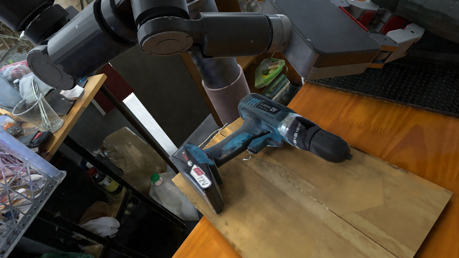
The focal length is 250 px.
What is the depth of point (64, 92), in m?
0.90
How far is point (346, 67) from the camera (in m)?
0.33
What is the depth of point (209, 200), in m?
0.38
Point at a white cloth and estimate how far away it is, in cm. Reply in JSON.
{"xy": [105, 228], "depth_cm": 99.0}
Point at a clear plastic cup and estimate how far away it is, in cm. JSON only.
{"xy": [34, 111], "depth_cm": 78.0}
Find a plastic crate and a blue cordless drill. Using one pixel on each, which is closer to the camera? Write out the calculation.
Plastic crate: pixel (29, 201), depth ≈ 65.9 cm
Blue cordless drill: pixel (201, 169), depth ≈ 38.7 cm
Compare the depths: 38.7 < 65.9
Answer: blue cordless drill
